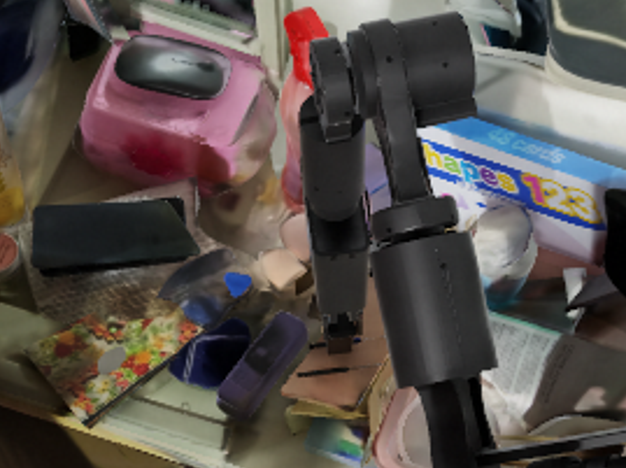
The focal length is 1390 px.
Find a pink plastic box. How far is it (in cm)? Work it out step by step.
Position in the image: (126, 136)
Edges: (86, 96), (274, 139)
Apparent span = sqrt((274 - 86)^2 + (139 - 96)^2) = 193 px
True span ≈ 18.9 cm
Distance from the camera = focal length * true span / apparent span = 1390 * 18.9 / 193 = 136.1 cm
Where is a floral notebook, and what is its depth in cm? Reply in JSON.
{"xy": [124, 364], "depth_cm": 132.4}
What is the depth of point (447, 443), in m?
0.934
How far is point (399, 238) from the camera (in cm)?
93.2
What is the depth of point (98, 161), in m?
1.418
